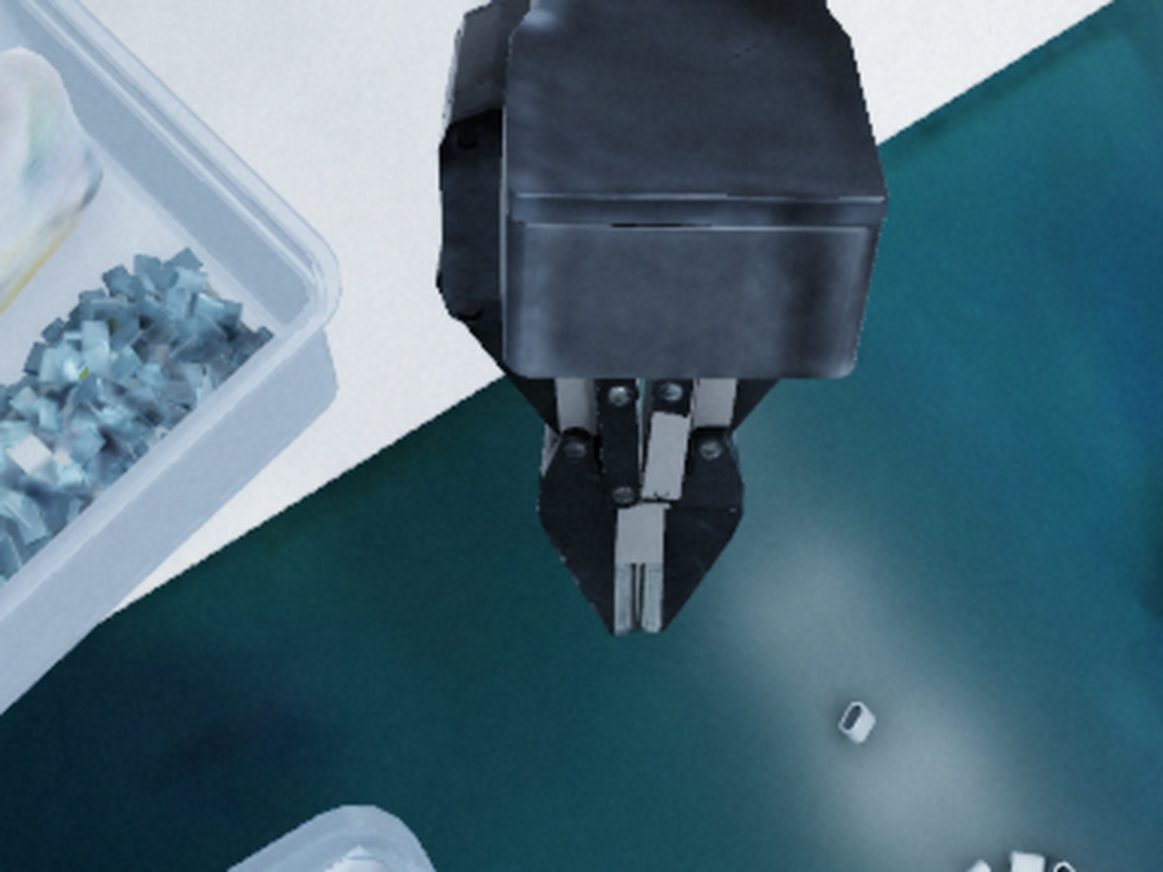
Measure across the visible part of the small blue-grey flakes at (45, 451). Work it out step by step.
Real size ≈ 3.6 cm
Opposite edges: (45, 385), (45, 495)
Apparent size = 495 - 385 = 110 px
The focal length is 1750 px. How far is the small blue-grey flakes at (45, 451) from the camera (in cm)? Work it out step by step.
Depth = focal length * real size / apparent size = 1750 * 3.6 / 110 = 57.3 cm
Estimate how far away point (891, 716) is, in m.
0.561
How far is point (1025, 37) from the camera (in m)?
0.619
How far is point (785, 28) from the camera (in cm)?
24.7
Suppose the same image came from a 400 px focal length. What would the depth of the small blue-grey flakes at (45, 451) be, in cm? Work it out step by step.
Depth = focal length * real size / apparent size = 400 * 3.6 / 110 = 13.1 cm
